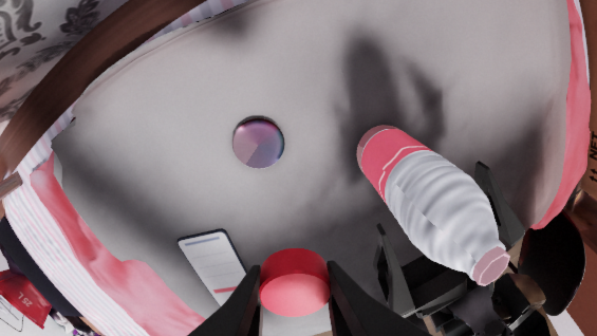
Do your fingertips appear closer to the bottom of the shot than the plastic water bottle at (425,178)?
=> yes
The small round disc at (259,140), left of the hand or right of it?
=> left
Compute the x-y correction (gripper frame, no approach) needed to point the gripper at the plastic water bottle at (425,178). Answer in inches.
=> right 3.6 in, then up 0.7 in
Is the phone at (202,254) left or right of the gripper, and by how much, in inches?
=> left 4.3 in
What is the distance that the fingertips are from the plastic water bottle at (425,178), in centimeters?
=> approx. 11.0 cm
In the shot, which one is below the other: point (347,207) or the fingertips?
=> the fingertips
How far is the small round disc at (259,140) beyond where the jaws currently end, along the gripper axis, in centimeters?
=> approx. 17.1 cm
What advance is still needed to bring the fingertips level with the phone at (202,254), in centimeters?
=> approx. 17.5 cm
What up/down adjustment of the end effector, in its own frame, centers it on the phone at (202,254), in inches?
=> down 5.9 in
